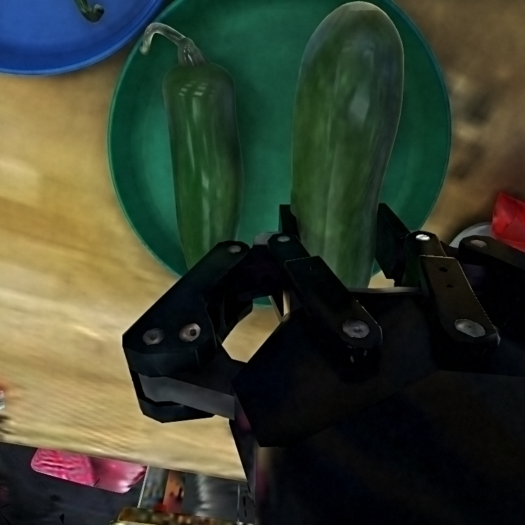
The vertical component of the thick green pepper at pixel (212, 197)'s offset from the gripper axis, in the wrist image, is 0.4 in up.
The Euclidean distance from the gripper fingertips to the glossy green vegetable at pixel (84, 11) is 5.5 in.
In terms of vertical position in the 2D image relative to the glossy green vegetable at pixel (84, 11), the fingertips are further down.
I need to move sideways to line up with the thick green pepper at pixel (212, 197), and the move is 2.3 in to the left.
